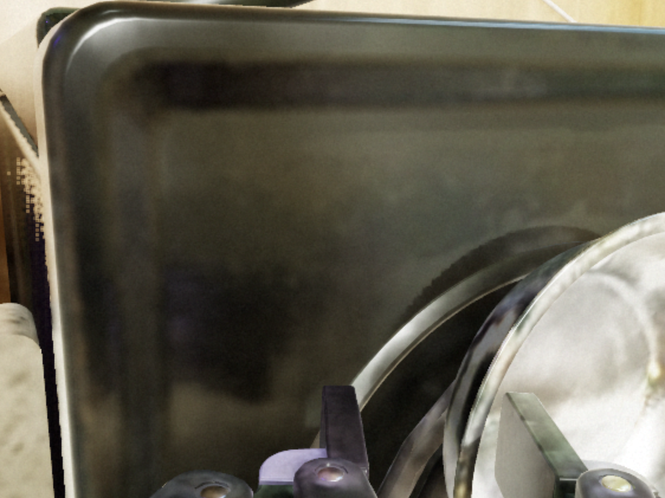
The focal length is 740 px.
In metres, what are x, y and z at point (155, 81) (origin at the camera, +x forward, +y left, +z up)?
(0.152, 0.036, 0.035)

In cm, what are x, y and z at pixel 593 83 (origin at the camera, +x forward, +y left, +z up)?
(20.2, -7.2, 4.6)

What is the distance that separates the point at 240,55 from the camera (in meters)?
0.156

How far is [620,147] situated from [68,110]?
154 millimetres

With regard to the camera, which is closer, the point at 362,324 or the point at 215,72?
the point at 215,72

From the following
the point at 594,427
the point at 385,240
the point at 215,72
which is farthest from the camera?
the point at 594,427

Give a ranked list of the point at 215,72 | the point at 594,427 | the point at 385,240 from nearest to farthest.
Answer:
the point at 215,72 < the point at 385,240 < the point at 594,427

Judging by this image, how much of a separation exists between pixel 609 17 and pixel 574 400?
1.398 metres

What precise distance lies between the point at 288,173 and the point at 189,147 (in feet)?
0.079

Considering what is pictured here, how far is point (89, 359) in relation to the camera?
0.512 ft

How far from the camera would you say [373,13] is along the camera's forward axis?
0.555 feet

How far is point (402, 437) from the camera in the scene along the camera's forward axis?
0.671ft

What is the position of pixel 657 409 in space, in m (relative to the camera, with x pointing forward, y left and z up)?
(0.222, -0.098, -0.049)

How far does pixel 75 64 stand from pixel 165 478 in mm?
97

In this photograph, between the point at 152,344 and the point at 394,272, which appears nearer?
the point at 152,344

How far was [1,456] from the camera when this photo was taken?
21.0 cm

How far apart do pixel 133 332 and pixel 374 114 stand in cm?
7.6

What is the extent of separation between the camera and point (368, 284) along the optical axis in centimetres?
18.9

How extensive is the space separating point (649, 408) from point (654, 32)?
4.34 inches

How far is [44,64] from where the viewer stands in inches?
5.61

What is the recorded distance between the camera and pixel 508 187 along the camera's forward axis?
0.201 metres

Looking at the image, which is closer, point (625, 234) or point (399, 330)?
point (625, 234)

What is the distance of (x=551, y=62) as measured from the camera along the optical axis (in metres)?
0.191
